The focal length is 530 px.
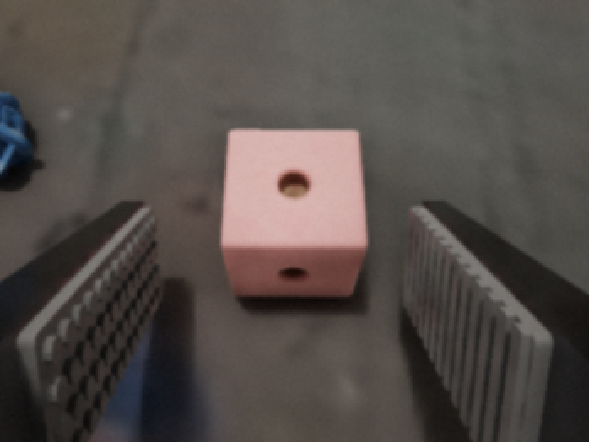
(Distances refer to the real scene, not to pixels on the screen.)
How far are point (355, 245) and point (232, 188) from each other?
28 mm

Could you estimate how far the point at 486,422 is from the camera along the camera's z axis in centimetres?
6.8

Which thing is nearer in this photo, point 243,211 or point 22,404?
point 22,404

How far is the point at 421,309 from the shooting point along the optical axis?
99mm

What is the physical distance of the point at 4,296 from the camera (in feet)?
0.21

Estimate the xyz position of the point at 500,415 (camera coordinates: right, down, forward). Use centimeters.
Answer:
(2.5, 2.4, 6.6)

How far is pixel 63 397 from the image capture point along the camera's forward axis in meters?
0.06

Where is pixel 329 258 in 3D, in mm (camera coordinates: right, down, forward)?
(7, 8, 110)

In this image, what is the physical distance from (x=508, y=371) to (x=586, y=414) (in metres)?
0.01

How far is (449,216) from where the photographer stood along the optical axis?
97 millimetres

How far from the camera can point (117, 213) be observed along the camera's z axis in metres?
0.10

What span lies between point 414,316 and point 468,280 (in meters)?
0.03

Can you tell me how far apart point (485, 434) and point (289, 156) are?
0.07 metres

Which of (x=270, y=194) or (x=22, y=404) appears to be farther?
(x=270, y=194)

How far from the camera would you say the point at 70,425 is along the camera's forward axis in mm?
63

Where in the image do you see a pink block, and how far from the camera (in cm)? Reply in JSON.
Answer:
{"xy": [277, 194], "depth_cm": 11.0}

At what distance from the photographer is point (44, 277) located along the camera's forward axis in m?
0.07

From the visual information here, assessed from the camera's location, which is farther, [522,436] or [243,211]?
[243,211]
